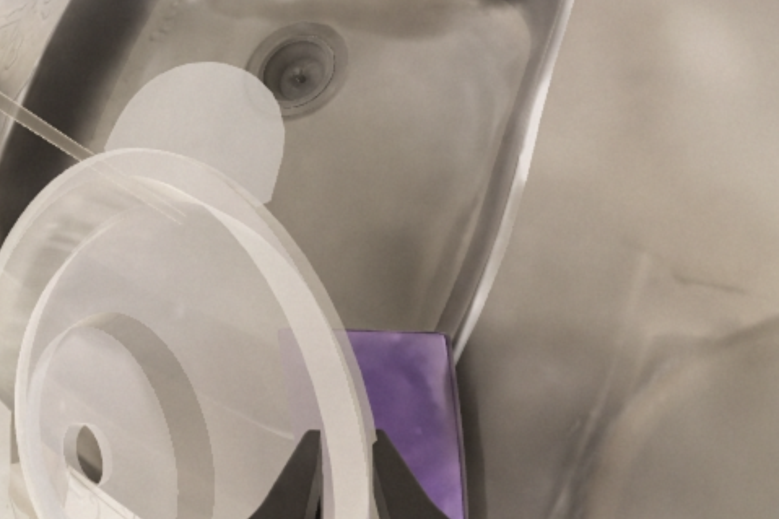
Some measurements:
Operator: In which direction and by how much should the end effector translate sideways to align with the drain strainer at 306,64? I need it in millimetres. Return JSON. Use signs: + is right.
Robot: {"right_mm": -29}
Operator: In the image, to point at the drain strainer at 306,64, up or down for the end effector? Return JSON.
Robot: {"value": "up"}
Operator: Would a 200 mm advance of the TCP along its approach vector fall short of the drain strainer at 306,64? Return JSON.
Robot: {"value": true}
